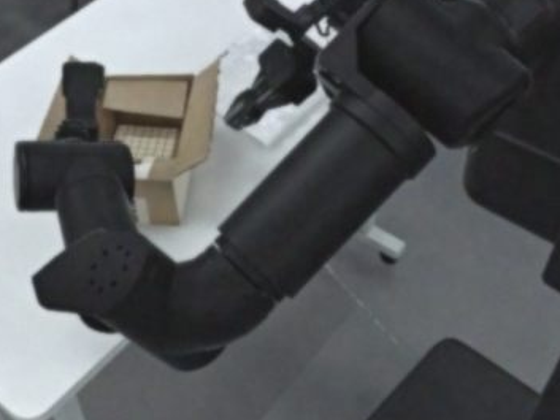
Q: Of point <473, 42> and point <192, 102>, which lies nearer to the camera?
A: point <473, 42>
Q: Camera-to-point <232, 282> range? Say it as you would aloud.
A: sixty-six centimetres
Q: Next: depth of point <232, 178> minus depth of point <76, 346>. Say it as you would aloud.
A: twenty-one centimetres
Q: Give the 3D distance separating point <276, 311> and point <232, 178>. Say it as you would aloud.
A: eighty-five centimetres
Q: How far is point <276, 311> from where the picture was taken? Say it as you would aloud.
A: two hundred eleven centimetres
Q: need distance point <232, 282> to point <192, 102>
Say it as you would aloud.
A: sixty-five centimetres
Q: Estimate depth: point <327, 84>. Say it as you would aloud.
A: seventy-one centimetres
